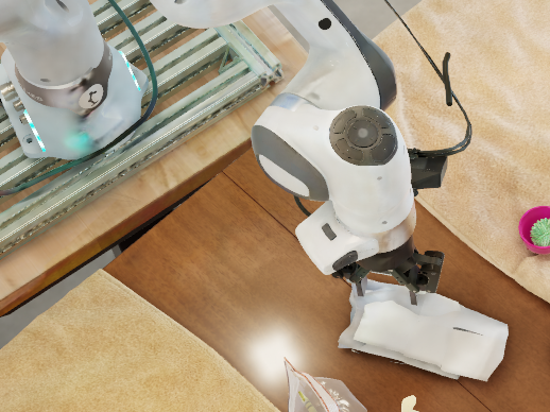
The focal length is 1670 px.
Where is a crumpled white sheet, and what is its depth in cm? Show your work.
Location: (389, 332)
Endpoints: (351, 310), (504, 352)
Size in the image = √((504 − 351)² + (352 − 310)²) = 159 px
Real size ≈ 19.1 cm
Distance = focal length × real size / size in the image = 1670 × 19.1 / 159 = 200.6 cm
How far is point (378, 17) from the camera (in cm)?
318.4
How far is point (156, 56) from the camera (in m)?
2.298
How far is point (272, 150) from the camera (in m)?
1.743
